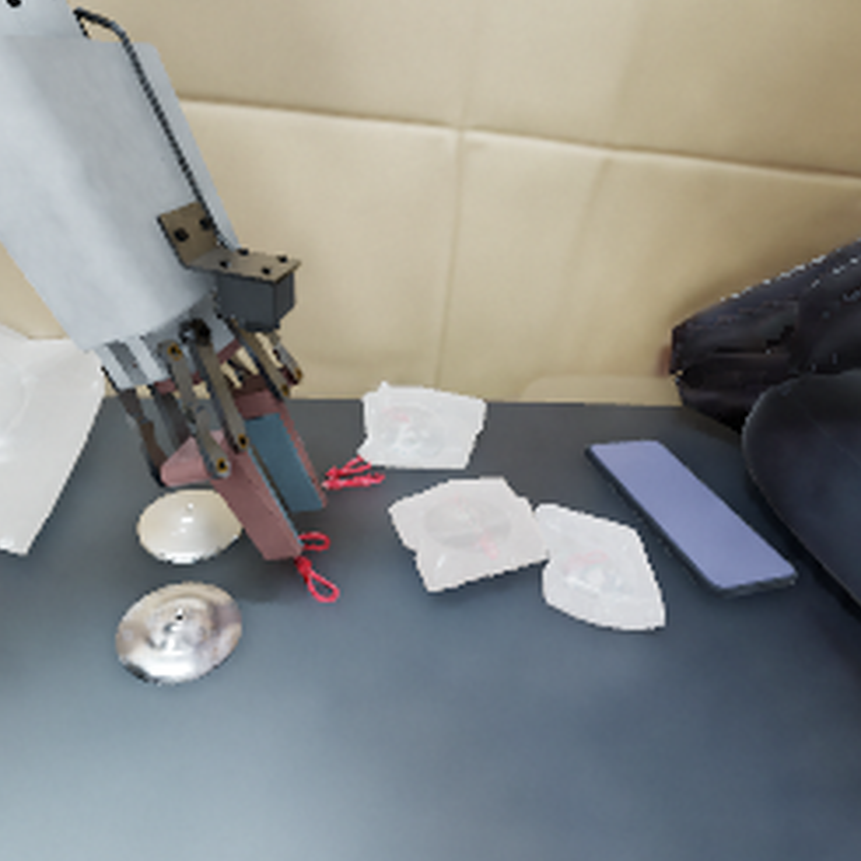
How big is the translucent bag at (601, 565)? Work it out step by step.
Actual size ≈ 5.6 cm
Edge pixels: (543, 572), (646, 561)
Size in the image = √((646 − 543)² + (572 − 561)²) = 104 px
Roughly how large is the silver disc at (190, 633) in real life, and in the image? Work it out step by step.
Actual size ≈ 5.2 cm
Edge pixels: (119, 633), (240, 633)
Size in the image = 240 − 119 = 121 px
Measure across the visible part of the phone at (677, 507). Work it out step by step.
Actual size ≈ 14.5 cm
Edge pixels: (612, 443), (760, 590)
Size in the image = √((760 − 612)² + (590 − 443)²) = 209 px
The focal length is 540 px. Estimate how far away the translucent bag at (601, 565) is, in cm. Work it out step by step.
Distance = focal length × actual size ÷ size in the image = 540 × 5.6 ÷ 104 = 29.1 cm
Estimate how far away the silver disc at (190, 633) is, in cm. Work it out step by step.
Distance = focal length × actual size ÷ size in the image = 540 × 5.2 ÷ 121 = 23.2 cm
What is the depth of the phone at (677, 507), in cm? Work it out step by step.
Distance = focal length × actual size ÷ size in the image = 540 × 14.5 ÷ 209 = 37.5 cm
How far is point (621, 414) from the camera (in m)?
0.466
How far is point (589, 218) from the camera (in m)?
0.367
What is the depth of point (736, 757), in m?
0.238
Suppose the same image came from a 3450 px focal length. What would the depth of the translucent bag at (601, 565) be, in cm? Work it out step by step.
Distance = focal length × actual size ÷ size in the image = 3450 × 5.6 ÷ 104 = 185.8 cm
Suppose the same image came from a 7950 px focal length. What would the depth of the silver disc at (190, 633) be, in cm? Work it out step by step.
Distance = focal length × actual size ÷ size in the image = 7950 × 5.2 ÷ 121 = 341.7 cm
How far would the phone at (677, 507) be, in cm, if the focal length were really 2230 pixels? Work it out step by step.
Distance = focal length × actual size ÷ size in the image = 2230 × 14.5 ÷ 209 = 154.7 cm
